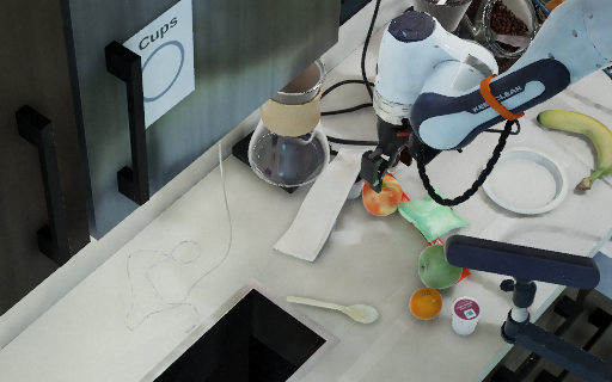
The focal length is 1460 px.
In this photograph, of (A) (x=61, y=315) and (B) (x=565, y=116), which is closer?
(A) (x=61, y=315)

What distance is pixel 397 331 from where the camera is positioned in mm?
2318

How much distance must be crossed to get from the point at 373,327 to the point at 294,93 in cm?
39.3

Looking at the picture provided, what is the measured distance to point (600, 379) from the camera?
1.672 meters

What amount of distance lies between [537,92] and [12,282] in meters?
0.825

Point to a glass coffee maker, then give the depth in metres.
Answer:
[286,156], 2.419 metres

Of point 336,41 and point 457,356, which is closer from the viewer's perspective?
point 336,41

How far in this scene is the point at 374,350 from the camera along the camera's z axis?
229.3 centimetres

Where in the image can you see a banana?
[605,148]

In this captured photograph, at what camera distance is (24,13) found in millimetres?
1327

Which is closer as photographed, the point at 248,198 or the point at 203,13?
the point at 203,13

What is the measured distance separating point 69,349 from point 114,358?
0.072 meters

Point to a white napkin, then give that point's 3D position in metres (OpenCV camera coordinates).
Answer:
(300, 245), at (-0.009, 0.090, 2.412)

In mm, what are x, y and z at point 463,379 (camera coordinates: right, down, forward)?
(244, 292, 2265)

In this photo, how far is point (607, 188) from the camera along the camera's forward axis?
252.7 centimetres

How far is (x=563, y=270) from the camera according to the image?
1.626 meters

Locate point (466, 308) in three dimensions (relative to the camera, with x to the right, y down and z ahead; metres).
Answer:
(0.253, 0.185, 2.295)

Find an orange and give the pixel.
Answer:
(432, 301)

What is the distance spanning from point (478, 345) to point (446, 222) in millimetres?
232

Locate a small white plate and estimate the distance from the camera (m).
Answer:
(526, 173), 2.539 m

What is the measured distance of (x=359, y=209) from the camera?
2477 mm

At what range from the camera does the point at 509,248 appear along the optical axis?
5.365 feet
